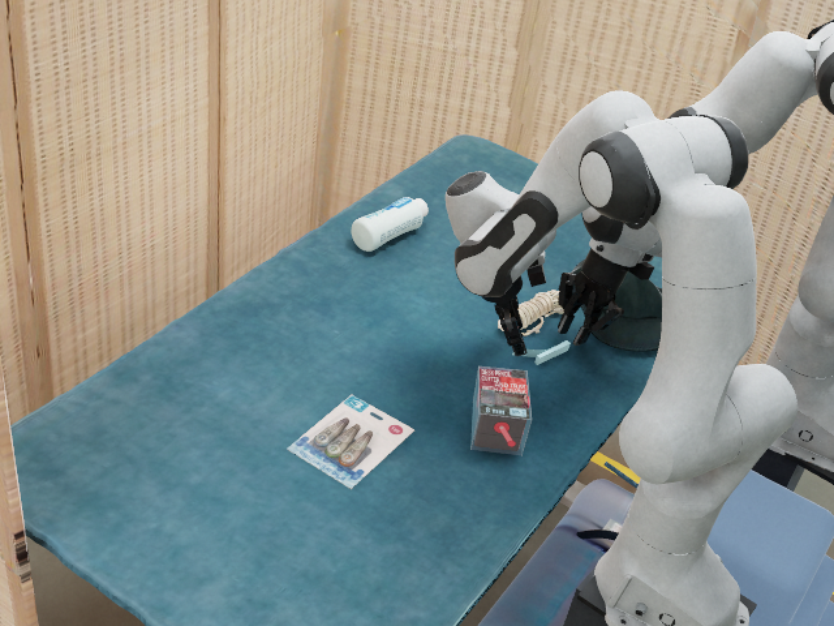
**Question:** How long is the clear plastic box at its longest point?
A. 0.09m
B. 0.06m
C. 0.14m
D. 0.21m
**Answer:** C

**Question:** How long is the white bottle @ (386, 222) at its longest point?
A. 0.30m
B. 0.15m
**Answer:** B

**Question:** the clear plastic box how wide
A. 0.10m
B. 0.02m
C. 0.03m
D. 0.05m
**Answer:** A

